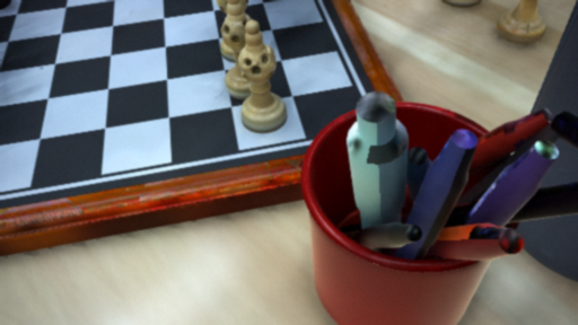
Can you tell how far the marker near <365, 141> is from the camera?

14.0 centimeters

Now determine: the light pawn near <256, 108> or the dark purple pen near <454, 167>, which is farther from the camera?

the light pawn

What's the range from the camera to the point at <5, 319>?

25.2 centimeters

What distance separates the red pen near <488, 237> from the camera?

12.8 centimeters

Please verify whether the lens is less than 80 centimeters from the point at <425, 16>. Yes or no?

yes

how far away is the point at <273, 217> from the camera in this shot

28.6 centimeters

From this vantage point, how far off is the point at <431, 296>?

19.0 centimeters

